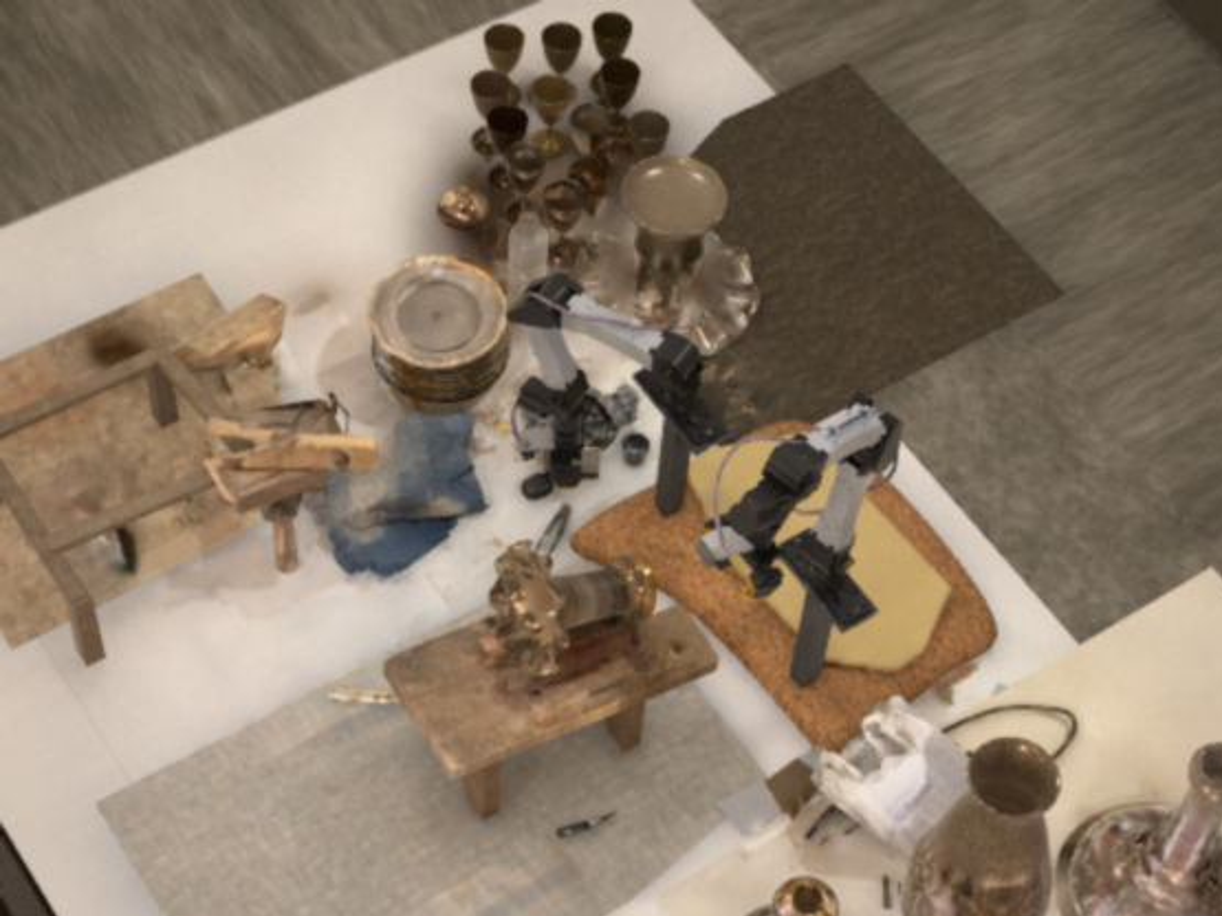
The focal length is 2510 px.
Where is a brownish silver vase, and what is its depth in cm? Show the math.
Location: (978, 846)
Edges: (911, 848), (1052, 860)
Apparent span = sqrt((1052 - 911)^2 + (860 - 848)^2) = 142 px
Real span ≈ 24.5 cm
Distance = focal length * real span / apparent span = 2510 * 24.5 / 142 = 433.1 cm
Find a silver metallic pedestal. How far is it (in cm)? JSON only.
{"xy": [1157, 890], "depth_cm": 448.5}
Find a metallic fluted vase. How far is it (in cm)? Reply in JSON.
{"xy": [518, 602], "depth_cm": 444.4}
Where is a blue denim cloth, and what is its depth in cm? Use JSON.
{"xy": [434, 485], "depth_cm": 495.6}
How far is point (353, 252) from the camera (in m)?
5.353
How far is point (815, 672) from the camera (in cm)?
475.1
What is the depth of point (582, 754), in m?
4.712
